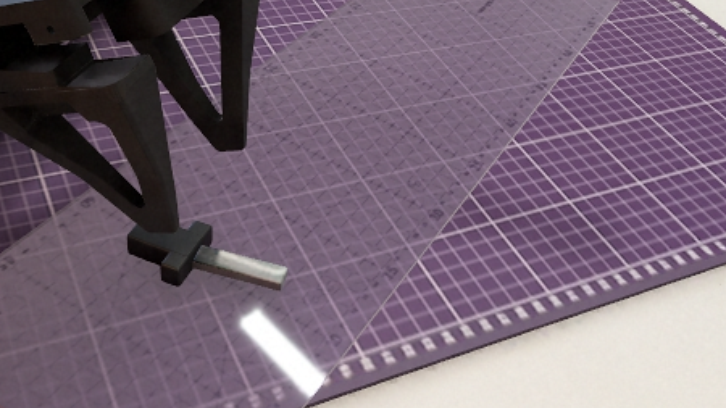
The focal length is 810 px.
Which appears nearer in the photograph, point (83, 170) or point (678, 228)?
point (83, 170)

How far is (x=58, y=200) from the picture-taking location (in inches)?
14.94

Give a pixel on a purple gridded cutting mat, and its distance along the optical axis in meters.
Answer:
(702, 184), 0.461 meters

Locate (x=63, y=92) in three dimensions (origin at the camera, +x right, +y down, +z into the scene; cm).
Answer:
(-9.1, -3.4, 24.6)

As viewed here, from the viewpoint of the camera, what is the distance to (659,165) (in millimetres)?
468

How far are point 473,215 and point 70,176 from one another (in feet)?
0.659

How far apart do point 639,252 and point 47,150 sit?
28.5 centimetres

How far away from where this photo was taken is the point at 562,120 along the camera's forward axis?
0.488 meters

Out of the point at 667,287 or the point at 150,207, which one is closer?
the point at 150,207

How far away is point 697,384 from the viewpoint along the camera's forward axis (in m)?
0.359

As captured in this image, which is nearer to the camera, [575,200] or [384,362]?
[384,362]

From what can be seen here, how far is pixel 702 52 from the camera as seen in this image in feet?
1.881

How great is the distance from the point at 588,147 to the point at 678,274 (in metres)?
0.100

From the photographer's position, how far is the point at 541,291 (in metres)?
0.382

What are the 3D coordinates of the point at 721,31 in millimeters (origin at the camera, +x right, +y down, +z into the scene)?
(263, -127, 601)

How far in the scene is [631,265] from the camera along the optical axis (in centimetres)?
40.4

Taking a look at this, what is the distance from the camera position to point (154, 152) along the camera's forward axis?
0.269 m

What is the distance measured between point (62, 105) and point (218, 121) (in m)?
0.083
